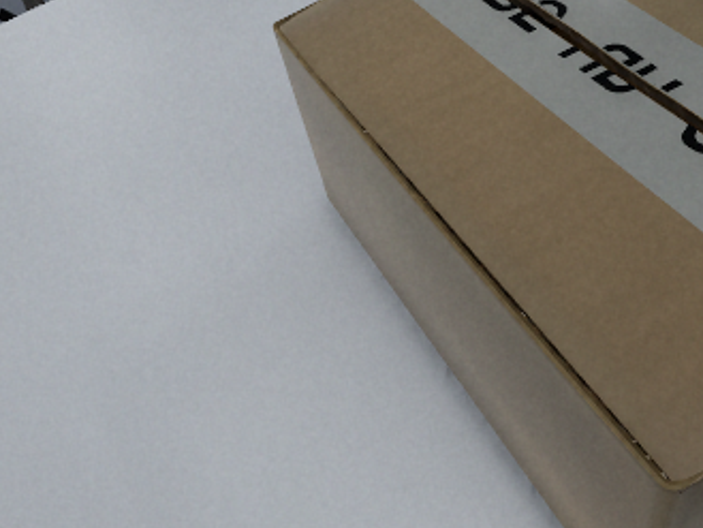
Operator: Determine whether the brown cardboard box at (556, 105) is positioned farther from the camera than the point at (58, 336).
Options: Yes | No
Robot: No
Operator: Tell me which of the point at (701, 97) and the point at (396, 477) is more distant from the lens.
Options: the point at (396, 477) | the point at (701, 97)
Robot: the point at (396, 477)
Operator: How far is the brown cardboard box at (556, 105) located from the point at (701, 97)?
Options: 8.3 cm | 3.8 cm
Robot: 3.8 cm
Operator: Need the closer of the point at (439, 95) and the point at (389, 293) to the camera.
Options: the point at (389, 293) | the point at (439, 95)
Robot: the point at (439, 95)
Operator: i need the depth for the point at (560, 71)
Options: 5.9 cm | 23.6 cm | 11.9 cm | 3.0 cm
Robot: 23.6 cm
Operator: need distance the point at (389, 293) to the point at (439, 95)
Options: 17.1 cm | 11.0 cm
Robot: 11.0 cm
